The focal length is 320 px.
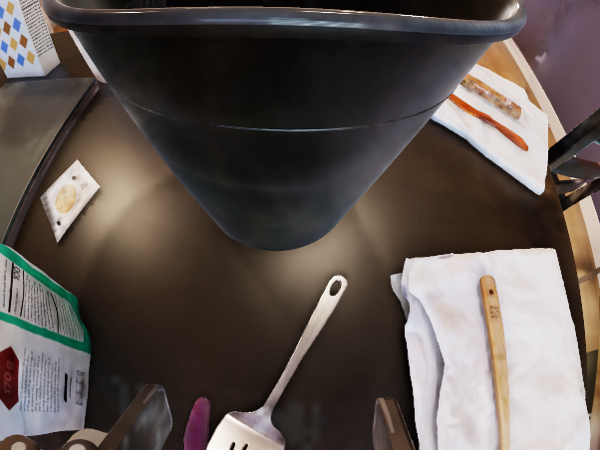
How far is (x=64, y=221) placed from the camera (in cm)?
31.9

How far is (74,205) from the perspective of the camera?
331mm

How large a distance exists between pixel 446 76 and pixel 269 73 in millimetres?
72

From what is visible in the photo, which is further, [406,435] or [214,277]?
[214,277]

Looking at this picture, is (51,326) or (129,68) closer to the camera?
(129,68)

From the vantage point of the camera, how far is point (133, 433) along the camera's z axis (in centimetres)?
7.1

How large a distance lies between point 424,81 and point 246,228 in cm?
18.5

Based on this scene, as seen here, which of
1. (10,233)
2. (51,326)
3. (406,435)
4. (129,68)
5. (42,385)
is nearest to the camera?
(406,435)

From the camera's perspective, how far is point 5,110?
0.386 meters

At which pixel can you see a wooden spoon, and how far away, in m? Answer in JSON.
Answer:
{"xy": [492, 319], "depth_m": 0.279}

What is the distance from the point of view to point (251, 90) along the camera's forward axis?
0.320 feet

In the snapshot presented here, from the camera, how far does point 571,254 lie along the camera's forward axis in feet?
1.154

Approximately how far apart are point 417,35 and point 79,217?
15.85 inches

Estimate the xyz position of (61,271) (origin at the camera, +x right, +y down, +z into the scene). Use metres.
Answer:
(-0.278, 0.057, 0.296)

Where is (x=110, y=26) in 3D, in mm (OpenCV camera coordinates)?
(-55, -56, 67)

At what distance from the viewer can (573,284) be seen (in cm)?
32.9

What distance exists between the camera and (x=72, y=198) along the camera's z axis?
1.105 ft

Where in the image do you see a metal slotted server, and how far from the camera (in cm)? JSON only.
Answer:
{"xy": [261, 424], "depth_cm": 24.7}

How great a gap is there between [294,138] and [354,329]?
0.740ft
